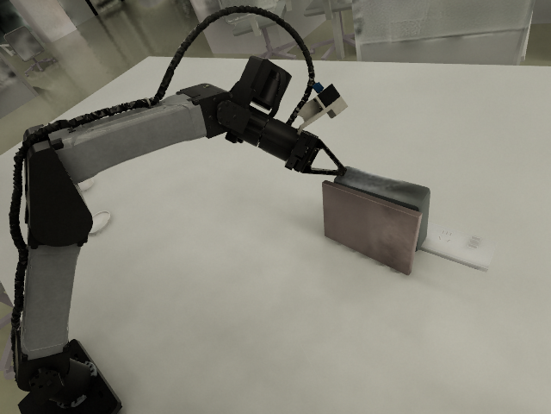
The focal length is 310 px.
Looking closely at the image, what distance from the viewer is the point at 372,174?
53.7 centimetres

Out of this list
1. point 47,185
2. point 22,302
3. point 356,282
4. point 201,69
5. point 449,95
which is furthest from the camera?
point 201,69

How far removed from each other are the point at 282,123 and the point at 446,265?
14.30 inches

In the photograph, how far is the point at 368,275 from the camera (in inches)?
21.99

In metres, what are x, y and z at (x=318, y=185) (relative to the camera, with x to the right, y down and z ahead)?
(0.102, -0.052, 0.746)

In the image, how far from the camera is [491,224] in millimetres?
554

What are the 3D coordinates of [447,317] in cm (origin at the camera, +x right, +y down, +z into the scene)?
(26.1, 16.8, 47.7)

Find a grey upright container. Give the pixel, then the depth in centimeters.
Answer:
(406,190), 49.3 centimeters

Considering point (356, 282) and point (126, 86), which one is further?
point (126, 86)

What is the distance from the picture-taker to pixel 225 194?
2.705 ft

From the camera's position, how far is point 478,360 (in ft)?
1.414

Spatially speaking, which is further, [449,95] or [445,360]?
[449,95]

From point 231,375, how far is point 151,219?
48.6 centimetres

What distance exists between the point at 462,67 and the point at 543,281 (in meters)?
0.665

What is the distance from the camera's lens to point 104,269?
77.1cm

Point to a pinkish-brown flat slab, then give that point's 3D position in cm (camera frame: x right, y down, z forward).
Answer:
(391, 228), at (18.7, 3.5, 50.5)

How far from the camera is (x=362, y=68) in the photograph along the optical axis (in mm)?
1047

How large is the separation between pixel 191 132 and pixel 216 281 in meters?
0.333

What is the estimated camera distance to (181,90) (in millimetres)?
458
